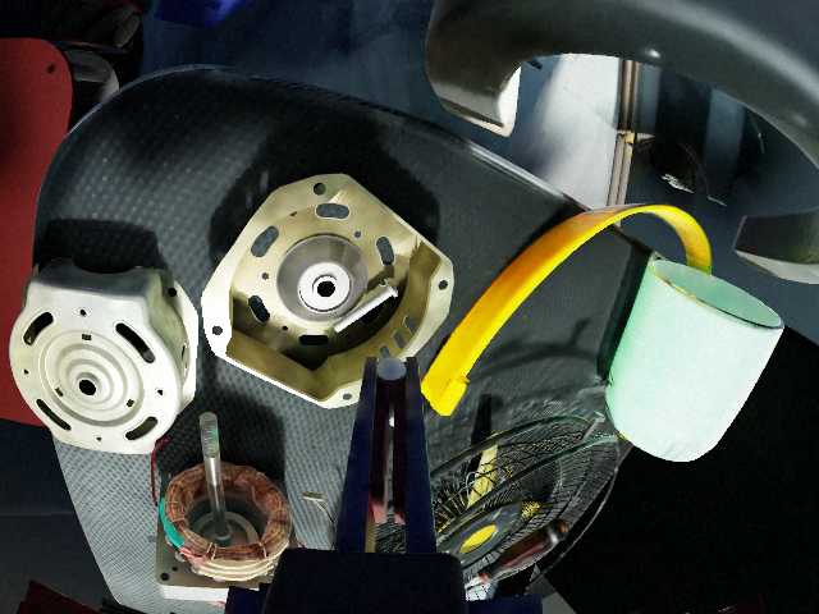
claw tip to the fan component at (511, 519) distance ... 11 inches.
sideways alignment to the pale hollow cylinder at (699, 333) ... Right: 7 inches.
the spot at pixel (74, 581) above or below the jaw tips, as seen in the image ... Below.
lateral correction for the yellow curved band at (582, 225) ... Right: 4 inches.
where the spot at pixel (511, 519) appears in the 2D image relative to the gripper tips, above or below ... Below.
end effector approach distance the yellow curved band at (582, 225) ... 4 inches.
